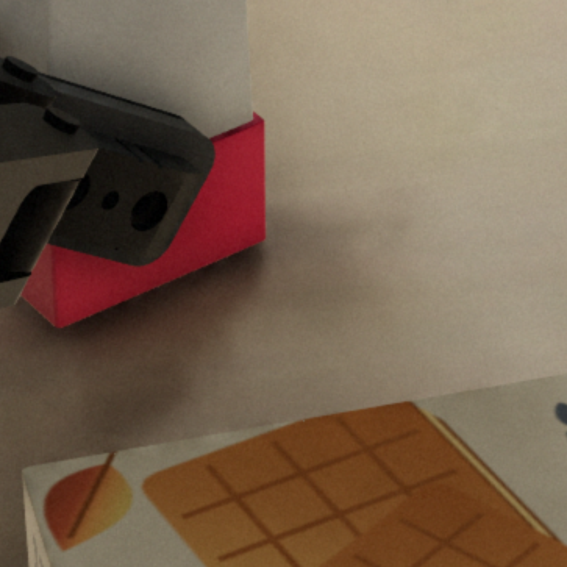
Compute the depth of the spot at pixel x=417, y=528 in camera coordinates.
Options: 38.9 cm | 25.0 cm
38.9 cm
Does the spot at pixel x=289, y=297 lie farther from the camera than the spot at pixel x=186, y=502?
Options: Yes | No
Yes
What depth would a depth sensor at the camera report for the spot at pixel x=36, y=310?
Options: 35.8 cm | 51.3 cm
51.3 cm
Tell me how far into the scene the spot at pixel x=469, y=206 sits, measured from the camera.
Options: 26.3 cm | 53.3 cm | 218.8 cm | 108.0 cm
53.3 cm
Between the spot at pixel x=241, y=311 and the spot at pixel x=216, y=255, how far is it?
1.1 cm
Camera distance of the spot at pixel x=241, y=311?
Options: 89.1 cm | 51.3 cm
51.3 cm
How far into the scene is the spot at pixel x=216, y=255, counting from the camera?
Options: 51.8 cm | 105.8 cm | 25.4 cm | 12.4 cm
51.8 cm
